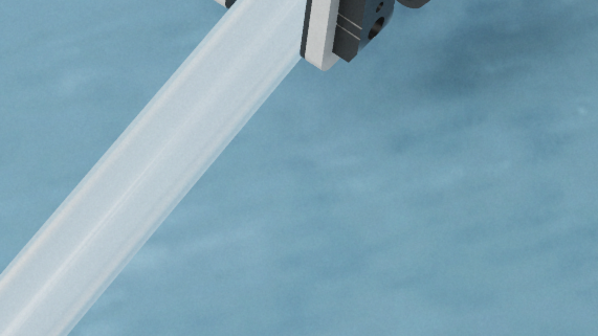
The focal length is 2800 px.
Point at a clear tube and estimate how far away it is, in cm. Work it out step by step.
Pixel: (119, 200)
Opposite edges: (142, 108), (209, 166)
Span in the image = sqrt((209 - 142)^2 + (166 - 108)^2) = 89 px
Real span ≈ 2.1 cm
Distance = focal length * real span / span in the image = 2800 * 2.1 / 89 = 66.1 cm
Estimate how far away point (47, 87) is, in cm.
72.6
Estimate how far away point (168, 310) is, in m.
0.696
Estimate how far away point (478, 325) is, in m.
0.690
